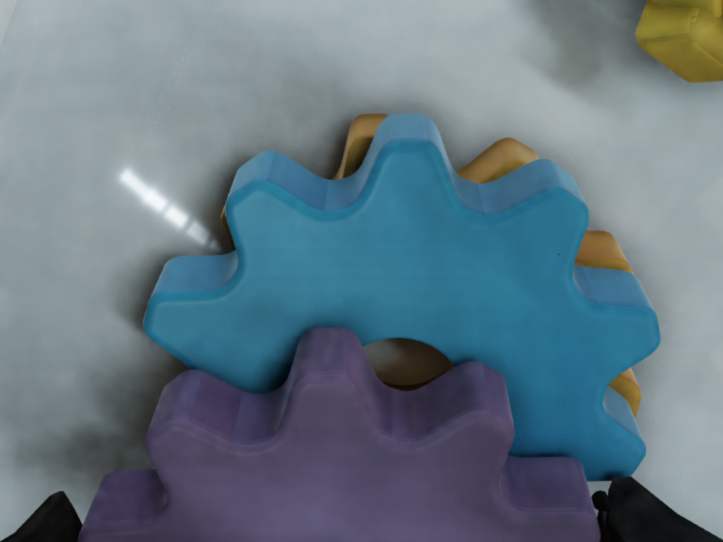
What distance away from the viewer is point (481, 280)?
10.3 cm

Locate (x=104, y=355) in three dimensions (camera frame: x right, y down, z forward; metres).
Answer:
(-0.031, 0.010, 0.129)

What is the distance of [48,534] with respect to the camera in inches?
4.24

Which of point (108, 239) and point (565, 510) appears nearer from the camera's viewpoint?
point (565, 510)

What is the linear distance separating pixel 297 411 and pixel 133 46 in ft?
0.145

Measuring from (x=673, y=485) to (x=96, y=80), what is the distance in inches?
3.35

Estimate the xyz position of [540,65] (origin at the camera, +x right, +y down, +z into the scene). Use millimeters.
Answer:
(19, -22, 113)

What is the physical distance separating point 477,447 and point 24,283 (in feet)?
0.193

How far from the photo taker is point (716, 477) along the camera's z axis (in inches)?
5.30

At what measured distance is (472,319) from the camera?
10.5cm

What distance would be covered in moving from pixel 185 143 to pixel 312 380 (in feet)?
0.116

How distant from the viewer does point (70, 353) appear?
12.9cm

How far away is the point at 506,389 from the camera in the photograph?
104 mm

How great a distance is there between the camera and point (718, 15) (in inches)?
3.47

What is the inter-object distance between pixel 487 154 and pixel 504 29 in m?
0.013

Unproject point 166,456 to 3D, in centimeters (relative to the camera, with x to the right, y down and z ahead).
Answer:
(-1.8, 1.7, 10.0)

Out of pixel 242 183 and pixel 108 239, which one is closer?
pixel 242 183

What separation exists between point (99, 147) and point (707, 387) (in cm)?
7.7

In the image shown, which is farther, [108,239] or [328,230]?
[108,239]

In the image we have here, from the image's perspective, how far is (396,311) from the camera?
10.5 cm

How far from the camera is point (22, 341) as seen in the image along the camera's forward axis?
0.129 metres
